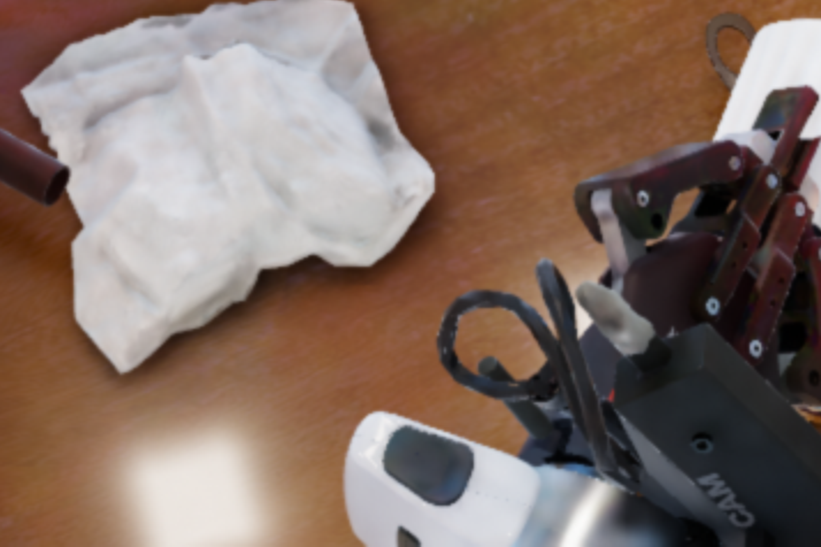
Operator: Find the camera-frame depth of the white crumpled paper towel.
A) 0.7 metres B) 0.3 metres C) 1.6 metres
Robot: C) 1.6 metres
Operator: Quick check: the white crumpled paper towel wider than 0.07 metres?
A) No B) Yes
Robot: B) Yes
